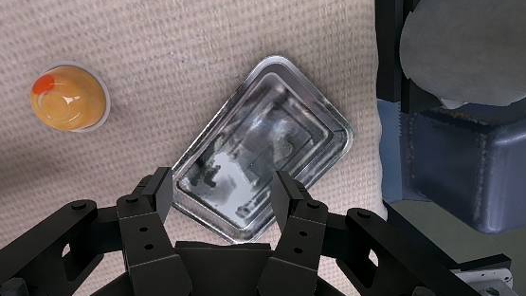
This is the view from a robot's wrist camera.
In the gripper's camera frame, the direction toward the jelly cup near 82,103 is up.
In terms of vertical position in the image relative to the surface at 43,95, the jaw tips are further down.
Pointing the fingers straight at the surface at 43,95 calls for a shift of 19.5 cm left and 3.2 cm up.
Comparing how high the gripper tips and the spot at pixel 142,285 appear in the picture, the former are higher.
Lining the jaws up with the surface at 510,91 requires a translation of 28.3 cm right and 3.9 cm up.
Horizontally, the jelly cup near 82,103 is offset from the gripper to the left.
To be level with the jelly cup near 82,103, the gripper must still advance 17.5 cm.
